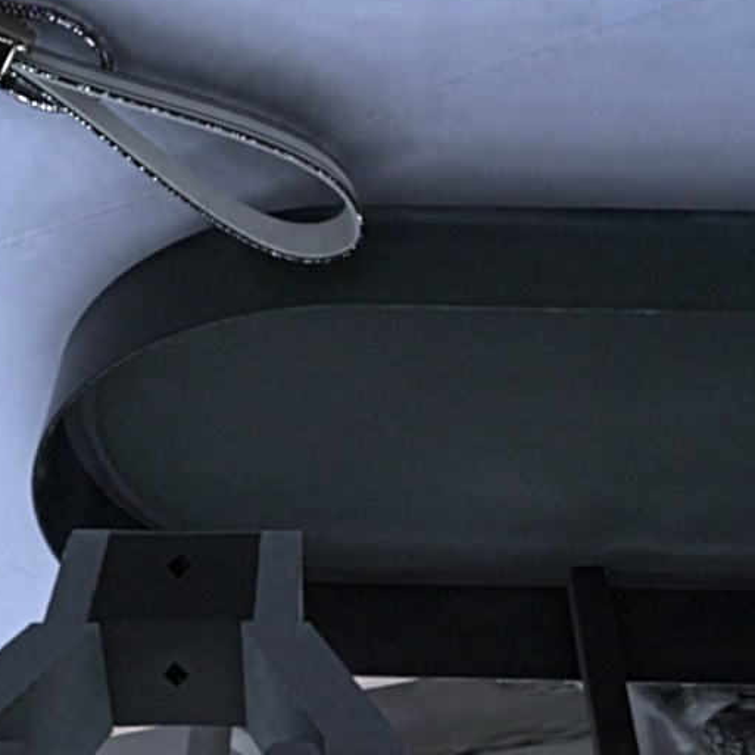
Q1. Quick sanity check: is the surface at (663,199) closer than 3.9 inches to the end effector tips? True or false?
A1. false

Q2. Quick sanity check: is the surface at (723,511) closer than 20 inches to the end effector tips? True or false?
A2. true

Q3. Quick sanity check: is the surface at (50,86) closer than 9 inches to the end effector tips? True or false?
A3. true

